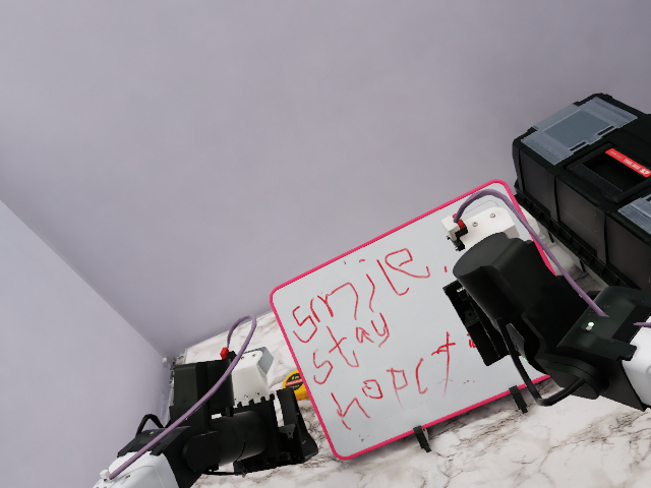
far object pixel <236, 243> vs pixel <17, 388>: pixel <236, 243>
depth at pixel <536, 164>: 0.910 metres
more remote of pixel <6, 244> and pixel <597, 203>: pixel <6, 244>
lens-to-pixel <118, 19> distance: 0.939 metres
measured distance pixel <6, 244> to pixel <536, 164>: 0.945 metres
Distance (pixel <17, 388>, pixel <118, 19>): 0.629 metres
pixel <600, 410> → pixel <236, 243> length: 0.731 metres
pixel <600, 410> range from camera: 0.789 metres
